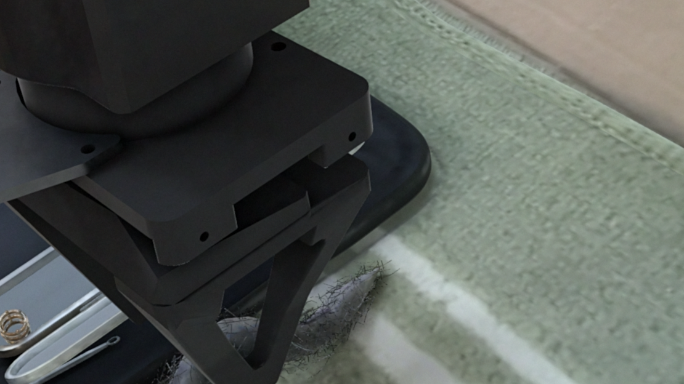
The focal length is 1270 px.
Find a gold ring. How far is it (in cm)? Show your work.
Location: (1, 327)
Opposite edges: (6, 310), (20, 339)
Span in pixels = sqrt((20 - 6)^2 + (339 - 310)^2) = 32 px
Real span ≈ 1.1 cm
Depth = focal length * real span / span in pixels = 1270 * 1.1 / 32 = 43.7 cm
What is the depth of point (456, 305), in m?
0.421
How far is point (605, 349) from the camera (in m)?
0.397
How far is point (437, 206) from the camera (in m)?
0.455
